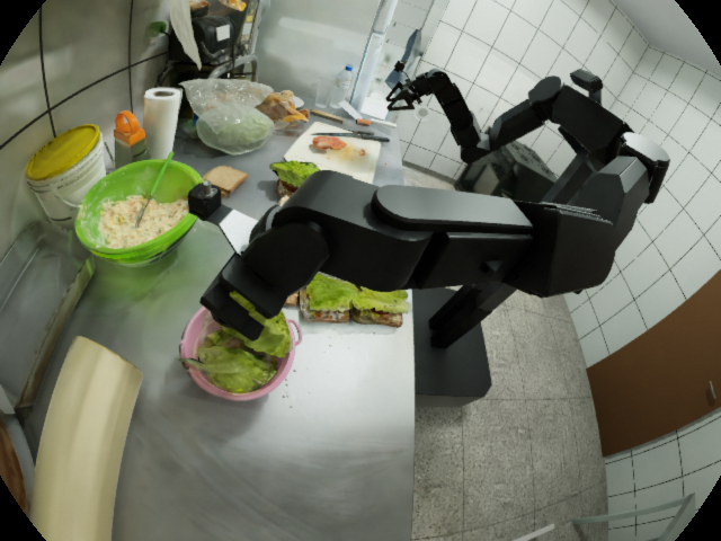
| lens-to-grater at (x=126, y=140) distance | 410 mm. |
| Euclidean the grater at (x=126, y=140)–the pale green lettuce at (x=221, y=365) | 503 mm. |
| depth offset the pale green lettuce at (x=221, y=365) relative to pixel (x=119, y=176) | -87 mm. |
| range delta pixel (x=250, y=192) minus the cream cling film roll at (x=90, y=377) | 439 mm. |
